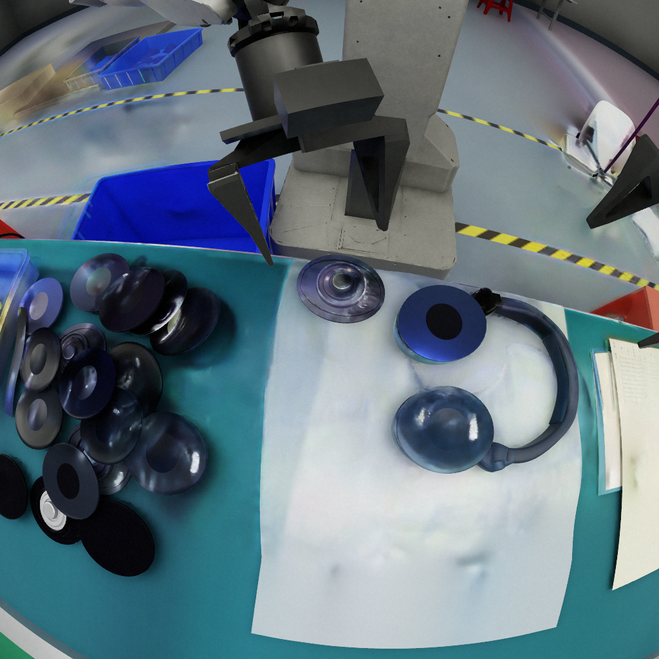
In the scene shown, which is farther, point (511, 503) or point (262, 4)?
point (511, 503)

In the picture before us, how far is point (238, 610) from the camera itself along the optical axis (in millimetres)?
205

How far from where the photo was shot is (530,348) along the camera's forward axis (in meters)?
0.292

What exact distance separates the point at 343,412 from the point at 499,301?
17.4 cm

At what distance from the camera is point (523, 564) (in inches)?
8.56

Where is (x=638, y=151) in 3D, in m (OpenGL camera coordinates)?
(0.195, 0.112, -0.130)

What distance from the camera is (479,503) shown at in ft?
0.789

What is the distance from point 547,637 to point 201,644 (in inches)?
12.90

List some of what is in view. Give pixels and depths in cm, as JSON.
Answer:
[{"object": "dark blue-grey headphones", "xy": [453, 431], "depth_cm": 24.2}, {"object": "speaker plate", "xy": [84, 287], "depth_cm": 29.0}]

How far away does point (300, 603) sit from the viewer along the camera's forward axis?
209 mm

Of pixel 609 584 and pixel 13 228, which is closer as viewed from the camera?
pixel 609 584

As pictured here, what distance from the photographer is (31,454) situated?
0.779 feet

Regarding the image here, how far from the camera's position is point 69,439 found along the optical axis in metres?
0.243

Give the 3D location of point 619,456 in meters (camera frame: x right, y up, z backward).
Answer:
(0.307, -0.134, -0.249)

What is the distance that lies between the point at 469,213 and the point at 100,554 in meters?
1.430

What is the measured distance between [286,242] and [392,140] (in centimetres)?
66.4

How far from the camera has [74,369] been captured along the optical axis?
0.257 metres

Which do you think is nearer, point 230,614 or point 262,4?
point 262,4
